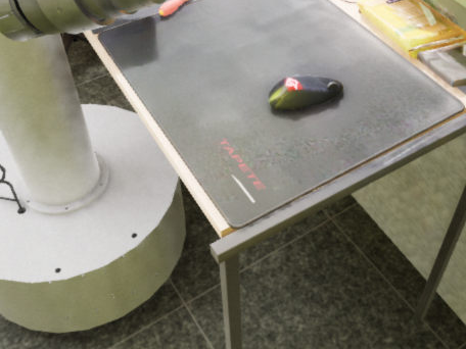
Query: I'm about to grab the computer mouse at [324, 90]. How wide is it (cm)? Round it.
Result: 5 cm.
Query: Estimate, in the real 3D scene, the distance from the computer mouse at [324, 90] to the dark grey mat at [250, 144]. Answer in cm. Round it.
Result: 14 cm.
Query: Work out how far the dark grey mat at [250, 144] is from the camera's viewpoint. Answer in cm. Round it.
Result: 81 cm.
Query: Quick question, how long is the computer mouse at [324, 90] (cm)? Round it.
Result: 11 cm.
